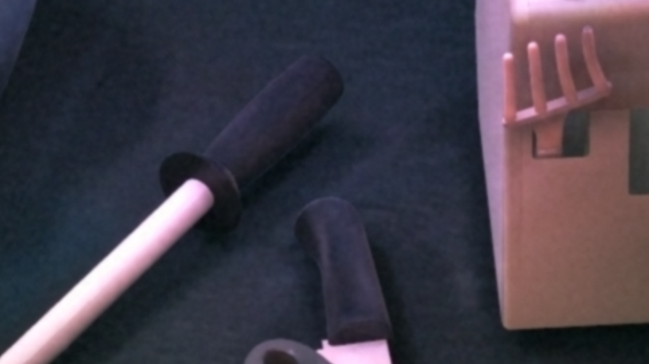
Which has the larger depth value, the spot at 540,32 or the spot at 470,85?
the spot at 470,85
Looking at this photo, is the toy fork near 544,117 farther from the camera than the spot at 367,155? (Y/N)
N
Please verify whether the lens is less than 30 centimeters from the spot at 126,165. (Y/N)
N
